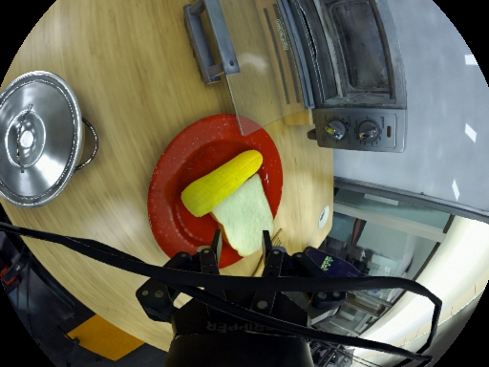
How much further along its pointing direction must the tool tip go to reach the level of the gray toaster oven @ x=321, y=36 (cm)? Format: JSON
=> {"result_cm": 20.0}
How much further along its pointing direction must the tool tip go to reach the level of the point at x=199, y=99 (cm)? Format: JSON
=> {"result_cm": 8.9}
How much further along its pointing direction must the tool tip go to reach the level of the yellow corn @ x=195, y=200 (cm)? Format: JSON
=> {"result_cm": 3.8}
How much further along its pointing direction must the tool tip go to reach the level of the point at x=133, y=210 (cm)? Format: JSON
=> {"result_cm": 2.0}
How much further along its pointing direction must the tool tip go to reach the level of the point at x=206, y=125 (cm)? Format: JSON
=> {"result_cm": 7.3}
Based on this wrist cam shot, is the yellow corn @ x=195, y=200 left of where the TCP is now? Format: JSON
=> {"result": true}
